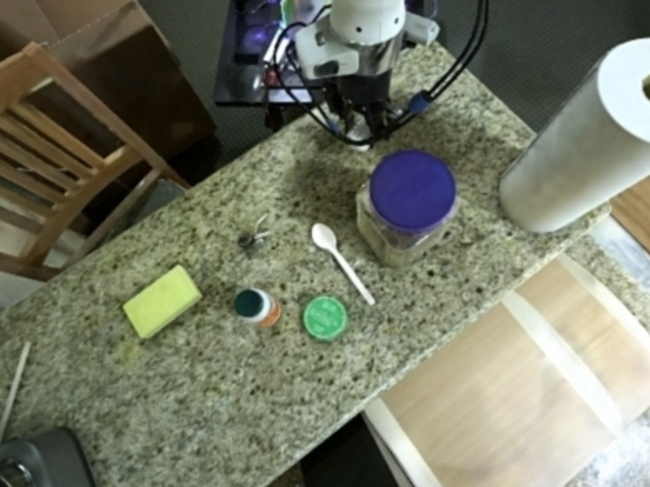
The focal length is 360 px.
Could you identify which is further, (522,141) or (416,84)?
(416,84)

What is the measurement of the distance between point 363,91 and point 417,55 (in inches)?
13.75

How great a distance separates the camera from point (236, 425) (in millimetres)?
575

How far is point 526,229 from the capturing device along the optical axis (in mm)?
613

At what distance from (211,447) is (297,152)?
0.525 m

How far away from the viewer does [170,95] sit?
1472mm

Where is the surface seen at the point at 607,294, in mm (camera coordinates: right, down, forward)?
(526, 94, 653)

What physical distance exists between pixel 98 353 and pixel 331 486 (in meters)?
0.438

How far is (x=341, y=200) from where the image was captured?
665 mm

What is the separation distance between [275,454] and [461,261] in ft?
1.405

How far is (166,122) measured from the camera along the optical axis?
5.118ft

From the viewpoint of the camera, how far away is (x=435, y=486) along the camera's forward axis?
0.597 m

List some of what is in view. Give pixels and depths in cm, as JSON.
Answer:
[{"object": "yellow kitchen sponge", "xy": [148, 322], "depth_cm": 61.4}, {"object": "wooden chair", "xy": [25, 75], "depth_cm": 76.6}, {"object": "dark grey appliance", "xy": [26, 473], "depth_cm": 50.2}]

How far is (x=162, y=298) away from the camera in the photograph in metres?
0.623

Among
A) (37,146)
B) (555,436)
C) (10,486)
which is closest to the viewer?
(10,486)

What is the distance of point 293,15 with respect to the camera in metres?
0.912

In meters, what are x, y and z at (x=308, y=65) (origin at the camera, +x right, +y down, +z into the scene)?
(-0.019, -0.212, 0.430)
